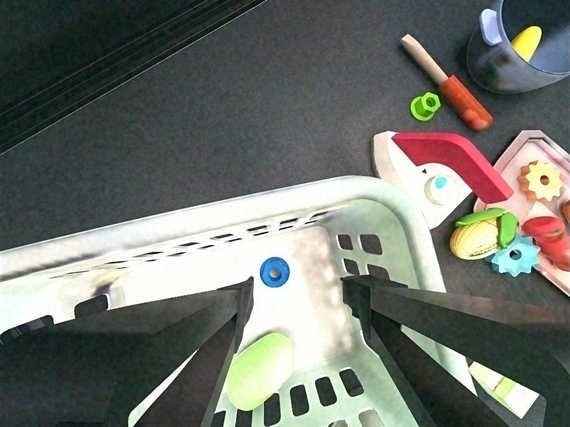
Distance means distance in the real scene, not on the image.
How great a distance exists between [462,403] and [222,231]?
0.11m

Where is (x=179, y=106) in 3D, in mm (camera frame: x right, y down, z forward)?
(-123, -125, 214)

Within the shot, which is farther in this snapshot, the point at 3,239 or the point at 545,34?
the point at 545,34

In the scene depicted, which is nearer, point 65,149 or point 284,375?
point 284,375

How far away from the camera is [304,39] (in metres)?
0.23

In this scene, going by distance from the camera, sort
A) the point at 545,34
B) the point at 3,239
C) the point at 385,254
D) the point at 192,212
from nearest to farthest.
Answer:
the point at 192,212 < the point at 385,254 < the point at 3,239 < the point at 545,34

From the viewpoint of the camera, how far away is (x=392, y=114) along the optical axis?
0.24 metres

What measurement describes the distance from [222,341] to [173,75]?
280mm

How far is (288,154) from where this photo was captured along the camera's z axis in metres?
0.22

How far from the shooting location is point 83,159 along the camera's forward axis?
200 millimetres

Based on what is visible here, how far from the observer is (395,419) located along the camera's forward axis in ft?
0.44

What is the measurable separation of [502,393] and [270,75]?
431 millimetres

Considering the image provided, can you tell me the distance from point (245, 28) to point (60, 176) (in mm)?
274

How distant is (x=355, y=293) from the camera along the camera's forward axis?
0.279 ft

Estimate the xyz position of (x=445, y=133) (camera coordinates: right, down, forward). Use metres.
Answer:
(0.146, -0.073, 0.166)

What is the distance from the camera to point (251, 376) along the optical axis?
6.06 inches

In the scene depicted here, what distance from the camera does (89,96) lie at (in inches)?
7.96
